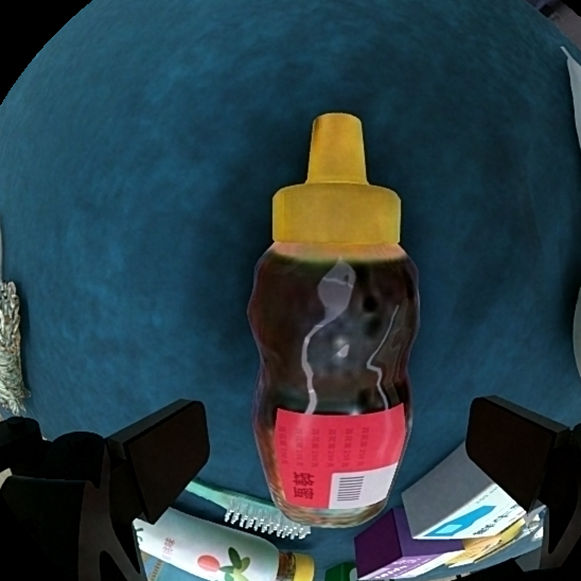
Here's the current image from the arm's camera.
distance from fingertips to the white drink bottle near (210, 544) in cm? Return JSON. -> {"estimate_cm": 19.0}
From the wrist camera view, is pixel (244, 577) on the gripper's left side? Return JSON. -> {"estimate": true}
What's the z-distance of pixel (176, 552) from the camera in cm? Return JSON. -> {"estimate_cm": 11.1}
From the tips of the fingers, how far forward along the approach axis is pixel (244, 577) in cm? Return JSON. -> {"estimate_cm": 5.1}
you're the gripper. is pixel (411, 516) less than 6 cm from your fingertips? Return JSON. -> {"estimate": false}
